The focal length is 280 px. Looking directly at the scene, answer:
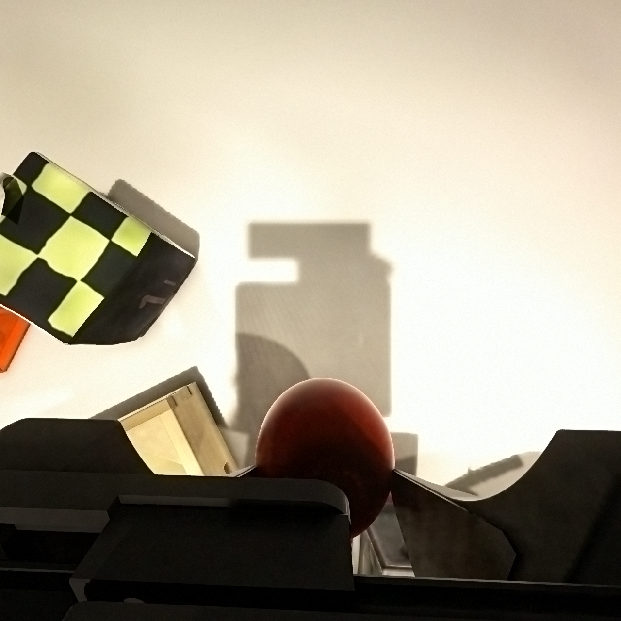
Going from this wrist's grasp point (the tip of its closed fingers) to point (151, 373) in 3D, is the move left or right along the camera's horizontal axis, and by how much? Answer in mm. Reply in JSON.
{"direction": "left", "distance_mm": 133}

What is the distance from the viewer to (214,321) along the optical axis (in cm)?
23.1

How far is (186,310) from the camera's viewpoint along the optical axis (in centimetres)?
23.0

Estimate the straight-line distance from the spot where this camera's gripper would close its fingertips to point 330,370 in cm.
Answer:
9.8

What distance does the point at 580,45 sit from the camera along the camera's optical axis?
26.8cm

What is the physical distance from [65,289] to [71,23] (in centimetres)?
25.4

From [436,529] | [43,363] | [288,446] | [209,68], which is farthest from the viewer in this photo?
[209,68]

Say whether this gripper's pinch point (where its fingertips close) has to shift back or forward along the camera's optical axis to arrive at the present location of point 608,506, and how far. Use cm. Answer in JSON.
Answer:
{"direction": "back", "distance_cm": 10.5}

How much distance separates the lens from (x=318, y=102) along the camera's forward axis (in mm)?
247

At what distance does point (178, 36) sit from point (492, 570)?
14.69 inches

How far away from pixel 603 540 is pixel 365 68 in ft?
1.067

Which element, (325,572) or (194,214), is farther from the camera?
(194,214)

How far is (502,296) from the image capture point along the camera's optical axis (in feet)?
0.822

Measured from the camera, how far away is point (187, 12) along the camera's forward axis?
242mm

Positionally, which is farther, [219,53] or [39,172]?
[219,53]

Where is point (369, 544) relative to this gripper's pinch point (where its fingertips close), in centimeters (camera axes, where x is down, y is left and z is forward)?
(4.6, -2.7, 1.3)

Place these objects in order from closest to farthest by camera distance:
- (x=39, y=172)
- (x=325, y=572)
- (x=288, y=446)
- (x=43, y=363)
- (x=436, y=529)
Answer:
1. (x=325, y=572)
2. (x=436, y=529)
3. (x=288, y=446)
4. (x=39, y=172)
5. (x=43, y=363)

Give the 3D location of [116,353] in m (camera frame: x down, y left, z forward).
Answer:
(0.034, 0.154, 0.225)

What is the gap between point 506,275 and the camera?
0.826ft

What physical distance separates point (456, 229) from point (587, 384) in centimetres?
18.1

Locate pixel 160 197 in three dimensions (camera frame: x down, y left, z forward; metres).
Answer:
(-0.093, 0.123, 0.233)

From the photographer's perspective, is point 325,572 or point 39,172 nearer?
point 325,572

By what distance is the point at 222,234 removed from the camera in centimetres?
23.5

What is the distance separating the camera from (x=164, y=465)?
218 millimetres

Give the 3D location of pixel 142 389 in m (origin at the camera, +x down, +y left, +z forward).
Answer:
(0.063, 0.133, 0.225)

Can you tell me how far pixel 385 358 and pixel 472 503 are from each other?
17.0cm

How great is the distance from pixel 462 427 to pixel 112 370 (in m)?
0.292
